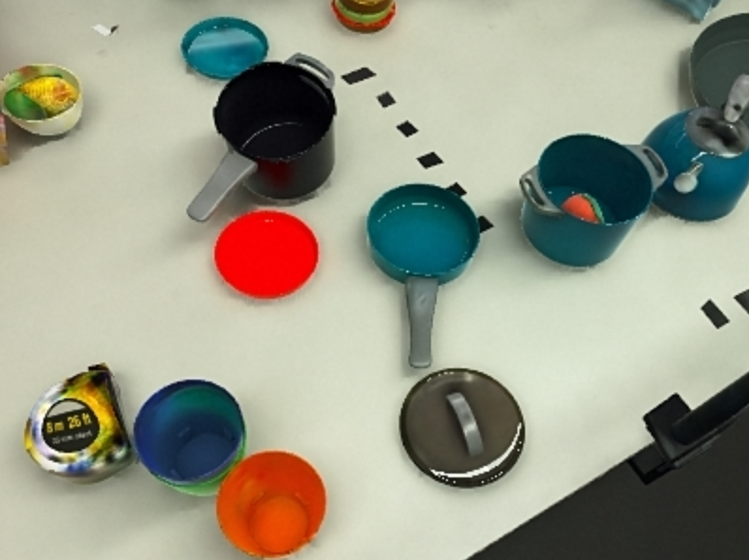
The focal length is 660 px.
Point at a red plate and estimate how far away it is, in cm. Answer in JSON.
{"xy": [245, 247], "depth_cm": 66.2}
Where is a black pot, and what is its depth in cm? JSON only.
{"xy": [268, 138], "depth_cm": 71.5}
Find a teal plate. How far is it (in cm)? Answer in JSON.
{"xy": [219, 57], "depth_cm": 77.4}
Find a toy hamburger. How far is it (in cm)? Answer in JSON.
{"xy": [354, 0], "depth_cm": 77.8}
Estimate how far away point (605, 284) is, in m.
0.682
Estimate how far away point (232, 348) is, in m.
0.614
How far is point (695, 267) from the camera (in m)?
0.701
